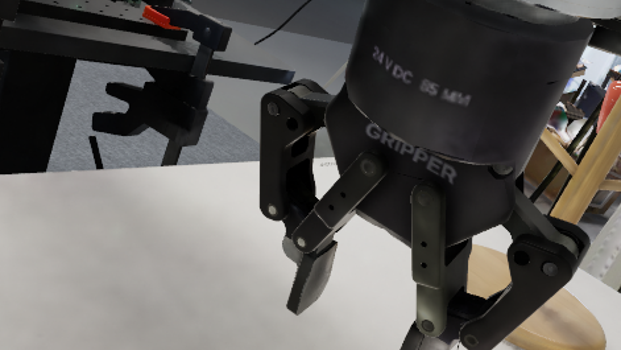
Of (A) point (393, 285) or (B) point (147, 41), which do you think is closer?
(A) point (393, 285)

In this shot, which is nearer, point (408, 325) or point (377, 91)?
point (377, 91)

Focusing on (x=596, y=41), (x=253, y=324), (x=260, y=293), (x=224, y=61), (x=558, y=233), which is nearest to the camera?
(x=558, y=233)

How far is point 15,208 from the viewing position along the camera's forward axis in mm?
438

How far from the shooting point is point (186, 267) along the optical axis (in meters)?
0.451

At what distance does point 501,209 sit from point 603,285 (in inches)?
22.69

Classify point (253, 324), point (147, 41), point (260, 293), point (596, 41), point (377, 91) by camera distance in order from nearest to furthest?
point (377, 91), point (596, 41), point (253, 324), point (260, 293), point (147, 41)

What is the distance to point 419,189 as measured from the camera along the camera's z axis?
25.1 cm

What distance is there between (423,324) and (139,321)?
6.98 inches

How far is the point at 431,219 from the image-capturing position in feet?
0.828

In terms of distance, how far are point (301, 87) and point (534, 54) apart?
112mm

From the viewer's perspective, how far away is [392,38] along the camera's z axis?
0.218 meters

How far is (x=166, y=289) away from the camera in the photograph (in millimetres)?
419

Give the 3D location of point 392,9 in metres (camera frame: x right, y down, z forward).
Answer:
(0.025, -0.051, 0.215)

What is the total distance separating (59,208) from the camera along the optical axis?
458 mm

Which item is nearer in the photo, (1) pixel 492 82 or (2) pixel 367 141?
(1) pixel 492 82

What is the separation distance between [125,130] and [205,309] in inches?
16.89

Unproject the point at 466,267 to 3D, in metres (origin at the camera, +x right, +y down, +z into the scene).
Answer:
(0.065, 0.038, 0.283)

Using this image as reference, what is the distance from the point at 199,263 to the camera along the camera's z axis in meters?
0.462

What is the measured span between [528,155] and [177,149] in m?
0.583

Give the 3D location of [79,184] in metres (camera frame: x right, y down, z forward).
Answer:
(-0.166, 0.007, 0.499)

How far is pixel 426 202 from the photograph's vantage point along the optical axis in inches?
9.86
